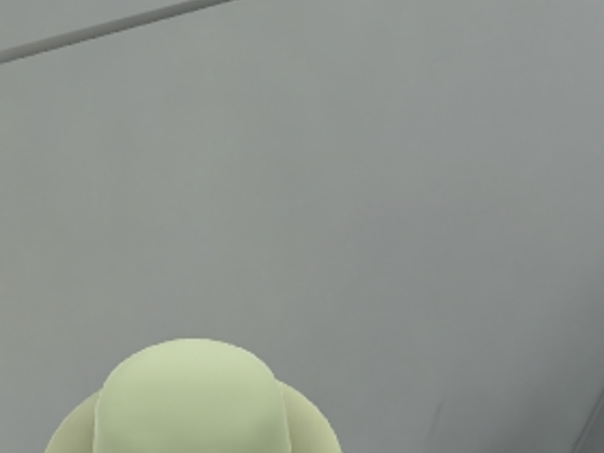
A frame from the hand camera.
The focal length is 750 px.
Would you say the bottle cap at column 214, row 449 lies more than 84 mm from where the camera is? no
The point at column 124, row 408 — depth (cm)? 6.0 cm
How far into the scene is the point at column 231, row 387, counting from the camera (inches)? 2.5 in
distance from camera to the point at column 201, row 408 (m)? 0.061 m
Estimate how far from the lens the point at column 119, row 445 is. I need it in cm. 5.8 cm
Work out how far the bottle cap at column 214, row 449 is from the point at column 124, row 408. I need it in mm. 9 mm
